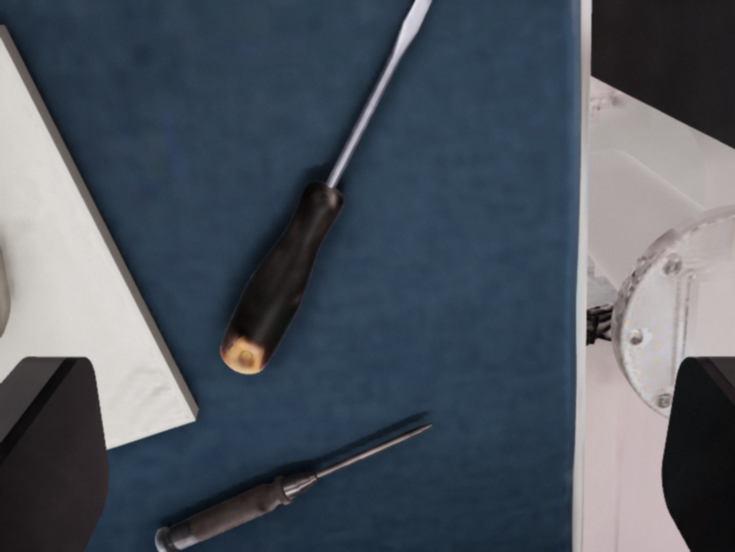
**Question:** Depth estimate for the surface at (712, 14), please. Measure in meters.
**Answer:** Approx. 0.547 meters.

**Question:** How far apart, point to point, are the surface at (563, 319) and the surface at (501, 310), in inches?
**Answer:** Approx. 1.3 inches.

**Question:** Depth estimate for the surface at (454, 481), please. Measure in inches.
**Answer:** Approx. 17.8 inches.

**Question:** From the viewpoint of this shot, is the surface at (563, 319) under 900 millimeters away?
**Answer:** Yes.

